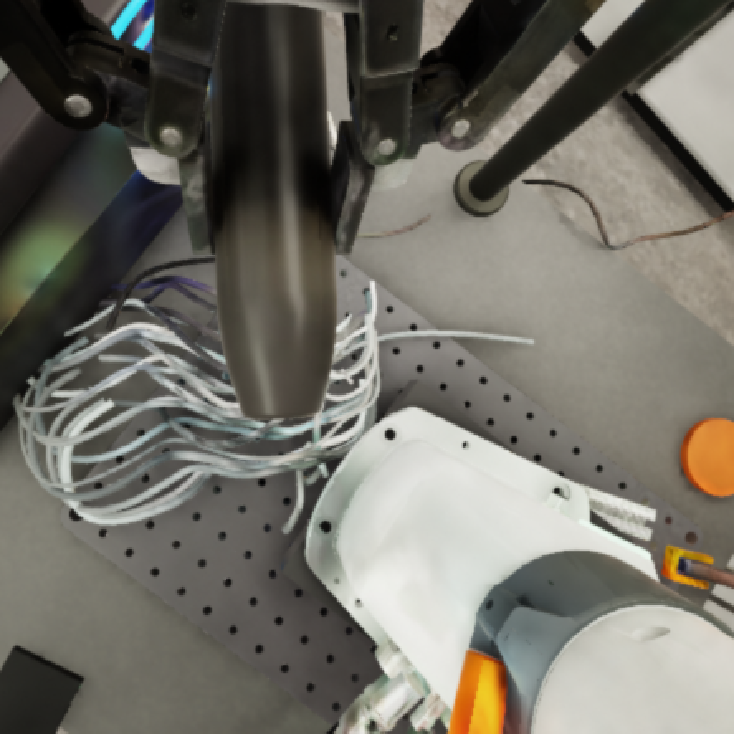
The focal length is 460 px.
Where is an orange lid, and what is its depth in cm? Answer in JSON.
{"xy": [721, 453], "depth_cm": 41.5}
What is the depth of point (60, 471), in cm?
35.3
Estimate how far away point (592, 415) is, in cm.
41.6
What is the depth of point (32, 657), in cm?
35.3
